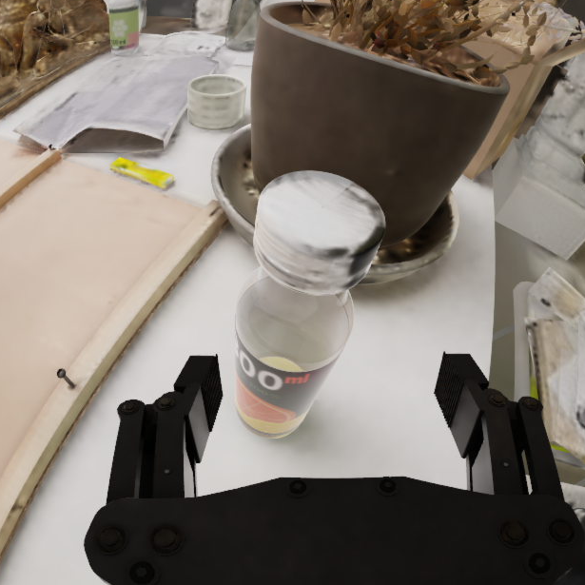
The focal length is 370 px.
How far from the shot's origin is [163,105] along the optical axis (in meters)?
0.472

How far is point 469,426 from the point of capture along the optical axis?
0.085 m

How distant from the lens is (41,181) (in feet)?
1.242

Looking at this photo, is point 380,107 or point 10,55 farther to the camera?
point 10,55

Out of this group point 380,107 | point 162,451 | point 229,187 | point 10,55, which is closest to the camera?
point 162,451

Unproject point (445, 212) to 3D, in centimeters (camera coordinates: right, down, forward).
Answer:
(17.5, -9.4, 39.4)

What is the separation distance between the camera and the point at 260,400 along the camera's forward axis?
0.186 metres

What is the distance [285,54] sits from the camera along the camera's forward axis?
223 millimetres

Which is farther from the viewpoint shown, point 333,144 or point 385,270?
point 385,270

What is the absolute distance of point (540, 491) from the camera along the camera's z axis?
5.5 centimetres

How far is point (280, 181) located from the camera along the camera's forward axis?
11.7 centimetres

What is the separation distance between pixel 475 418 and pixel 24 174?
508 millimetres

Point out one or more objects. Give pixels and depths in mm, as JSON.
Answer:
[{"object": "dark plant pot", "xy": [419, 140], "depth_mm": 236}, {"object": "pale grey paper", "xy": [118, 90], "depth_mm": 512}, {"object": "small yellow block", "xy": [156, 179], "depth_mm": 389}]

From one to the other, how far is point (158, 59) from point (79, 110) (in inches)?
8.68

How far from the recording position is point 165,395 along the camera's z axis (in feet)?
0.301

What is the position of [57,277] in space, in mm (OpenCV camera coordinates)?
(-222, -18, 302)

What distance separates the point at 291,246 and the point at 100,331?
0.223 m

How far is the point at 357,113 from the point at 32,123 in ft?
1.697
